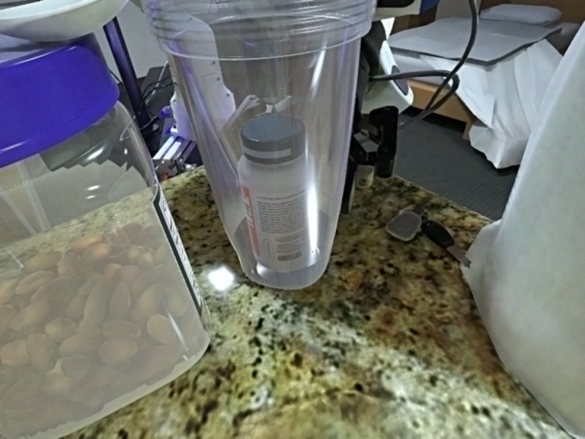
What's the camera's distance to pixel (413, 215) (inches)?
11.4 inches
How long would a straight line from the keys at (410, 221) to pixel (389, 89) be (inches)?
5.8 inches
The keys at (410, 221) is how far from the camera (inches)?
11.2 inches
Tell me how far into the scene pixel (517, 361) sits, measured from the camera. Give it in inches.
7.2 inches
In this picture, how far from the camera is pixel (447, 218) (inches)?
11.5 inches
